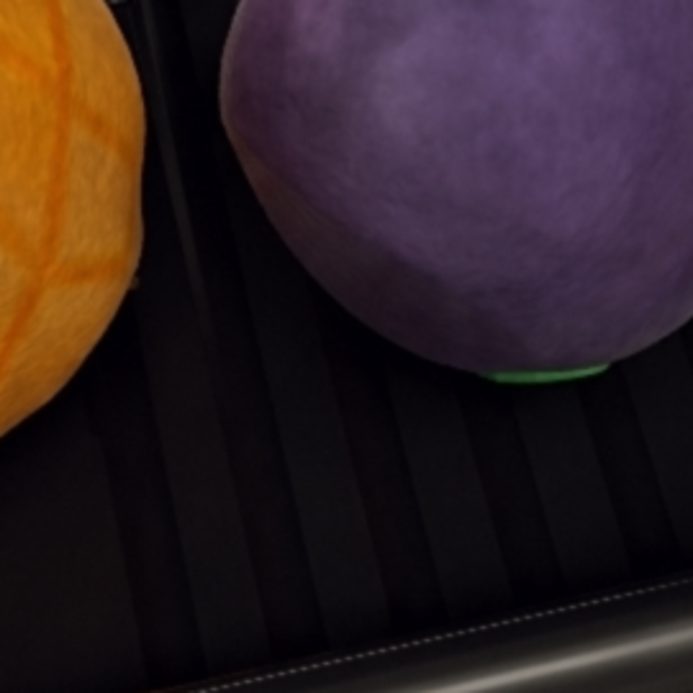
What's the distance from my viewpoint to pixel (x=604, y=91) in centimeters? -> The scene depth at pixel (x=604, y=91) is 17.1 cm.
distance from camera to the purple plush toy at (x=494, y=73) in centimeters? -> The z-distance from the camera to the purple plush toy at (x=494, y=73) is 16.7 cm.
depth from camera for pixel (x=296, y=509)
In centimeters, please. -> The camera sees pixel (x=296, y=509) at a depth of 22.6 cm.
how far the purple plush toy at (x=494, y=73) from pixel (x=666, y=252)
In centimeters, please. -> The real-world distance between the purple plush toy at (x=494, y=73) and pixel (x=666, y=252) is approximately 3.8 cm.
